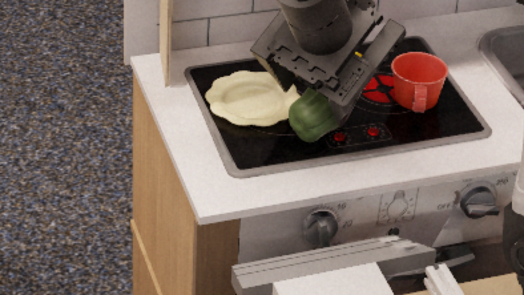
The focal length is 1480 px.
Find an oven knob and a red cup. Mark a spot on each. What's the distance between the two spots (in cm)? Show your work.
Oven knob: at (480, 207), depth ≈ 146.1 cm
Red cup: at (416, 69), depth ≈ 155.2 cm
Difference across the image ≈ 14.6 cm
Depth difference = 155.2 - 146.1 = 9.1 cm
Distance = sqrt(difference across the image^2 + depth difference^2) = sqrt(14.6^2 + 9.1^2) = 17.2 cm
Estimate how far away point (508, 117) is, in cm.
153.3
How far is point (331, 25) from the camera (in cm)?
134.5
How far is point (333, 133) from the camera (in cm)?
148.1
